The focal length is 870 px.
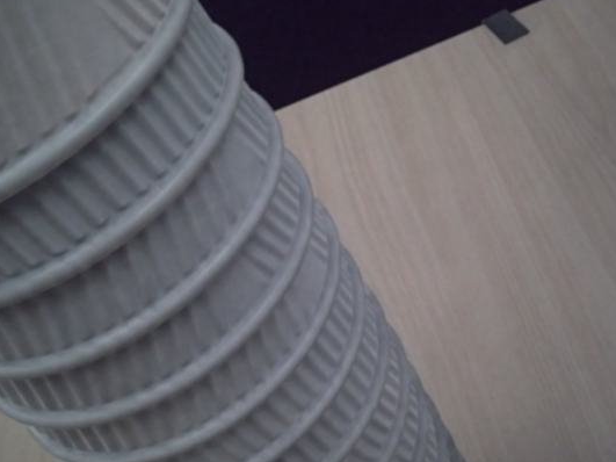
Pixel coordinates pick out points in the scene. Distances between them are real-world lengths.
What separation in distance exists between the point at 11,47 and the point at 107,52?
0.046ft

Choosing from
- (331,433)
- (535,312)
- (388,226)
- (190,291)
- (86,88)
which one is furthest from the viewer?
(388,226)

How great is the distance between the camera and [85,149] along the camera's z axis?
127 millimetres

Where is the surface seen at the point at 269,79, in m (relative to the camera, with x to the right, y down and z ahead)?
(-0.074, -0.293, 1.678)

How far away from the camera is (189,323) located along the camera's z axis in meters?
0.148

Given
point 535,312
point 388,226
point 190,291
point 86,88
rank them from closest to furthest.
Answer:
1. point 86,88
2. point 190,291
3. point 535,312
4. point 388,226

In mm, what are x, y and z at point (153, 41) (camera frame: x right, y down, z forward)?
(-23, -28, 130)

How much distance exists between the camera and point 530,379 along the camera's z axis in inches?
16.11

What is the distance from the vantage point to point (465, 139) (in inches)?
22.09

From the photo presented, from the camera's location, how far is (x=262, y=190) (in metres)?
0.152

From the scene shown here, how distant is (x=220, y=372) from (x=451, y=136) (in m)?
0.436

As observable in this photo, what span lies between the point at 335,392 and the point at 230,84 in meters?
0.066

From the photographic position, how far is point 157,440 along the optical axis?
161 mm

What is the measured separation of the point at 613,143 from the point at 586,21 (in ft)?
0.457

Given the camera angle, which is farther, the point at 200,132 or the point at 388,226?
the point at 388,226

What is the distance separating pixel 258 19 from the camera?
160.3 cm

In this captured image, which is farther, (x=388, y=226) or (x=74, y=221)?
(x=388, y=226)

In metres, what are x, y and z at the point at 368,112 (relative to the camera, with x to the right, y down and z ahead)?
(0.044, -0.087, 0.630)

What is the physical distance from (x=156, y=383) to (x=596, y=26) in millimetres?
524

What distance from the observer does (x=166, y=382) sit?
5.95 inches

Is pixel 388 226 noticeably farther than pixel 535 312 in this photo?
Yes

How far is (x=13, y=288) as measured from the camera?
0.431ft
